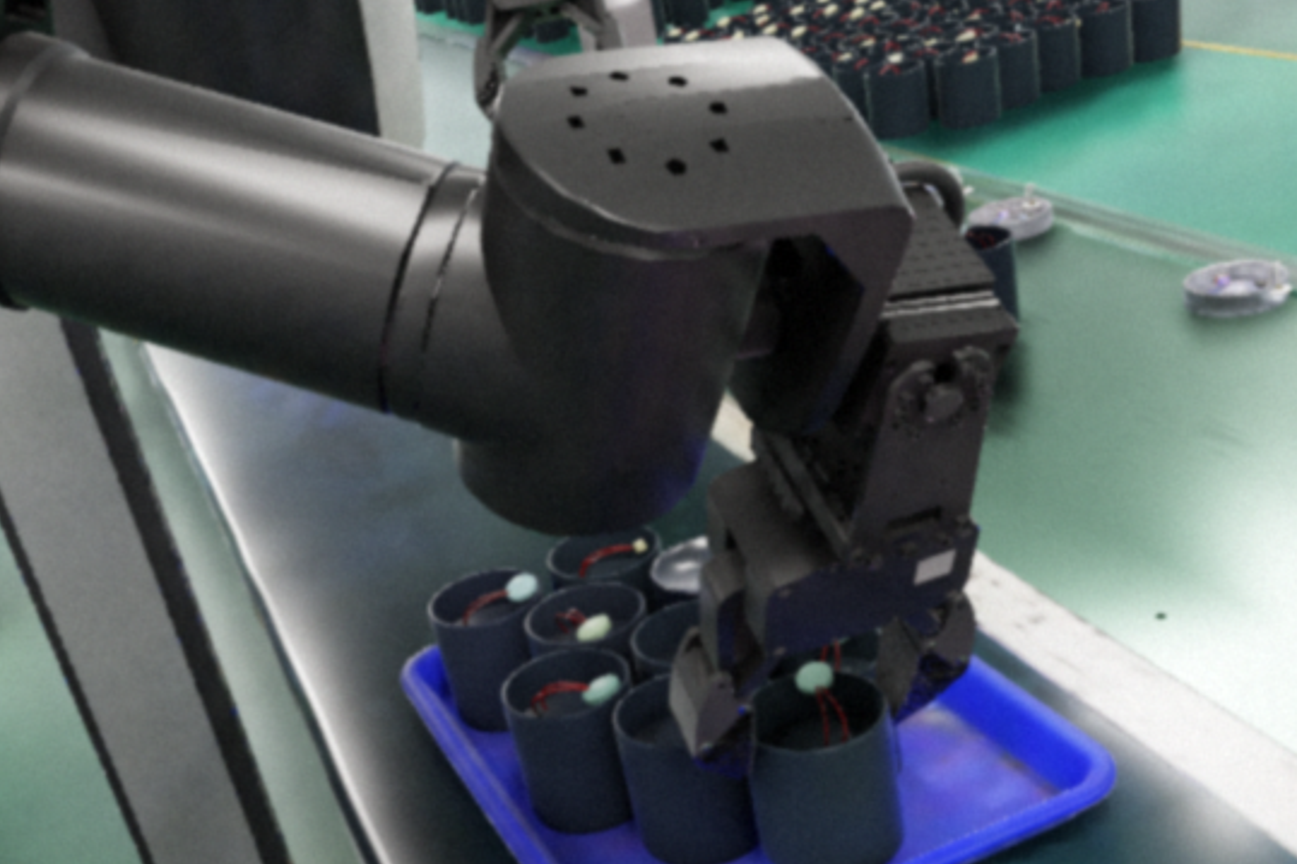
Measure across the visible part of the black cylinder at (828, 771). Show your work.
Real size ~ 6.2 cm
Edges: (748, 782), (897, 762)
Size in pixels = sqrt((897 - 748)**2 + (782 - 762)**2) = 150 px
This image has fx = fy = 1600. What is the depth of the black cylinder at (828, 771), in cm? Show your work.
Distance = focal length * real size / size in pixels = 1600 * 6.2 / 150 = 66.1 cm
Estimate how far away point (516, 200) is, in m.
0.394
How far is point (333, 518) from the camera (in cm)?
119.1
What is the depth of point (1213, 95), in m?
1.591
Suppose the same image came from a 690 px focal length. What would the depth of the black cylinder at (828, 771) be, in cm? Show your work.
Distance = focal length * real size / size in pixels = 690 * 6.2 / 150 = 28.5 cm
